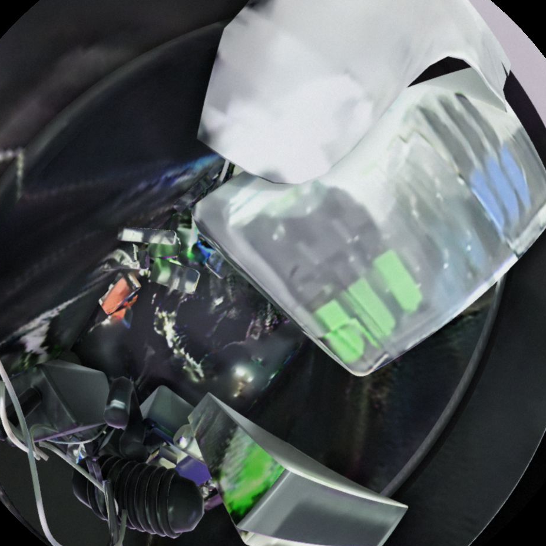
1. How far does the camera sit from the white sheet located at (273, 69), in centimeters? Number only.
4.6
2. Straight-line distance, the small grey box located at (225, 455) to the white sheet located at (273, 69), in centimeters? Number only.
9.2
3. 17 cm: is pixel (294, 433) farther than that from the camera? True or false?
False
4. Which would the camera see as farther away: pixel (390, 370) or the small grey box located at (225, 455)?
pixel (390, 370)
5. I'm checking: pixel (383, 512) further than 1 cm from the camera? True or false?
True
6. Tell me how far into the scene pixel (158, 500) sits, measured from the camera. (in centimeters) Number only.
3.9
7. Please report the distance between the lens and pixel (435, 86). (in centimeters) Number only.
6.2
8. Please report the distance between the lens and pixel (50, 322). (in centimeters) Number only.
7.4
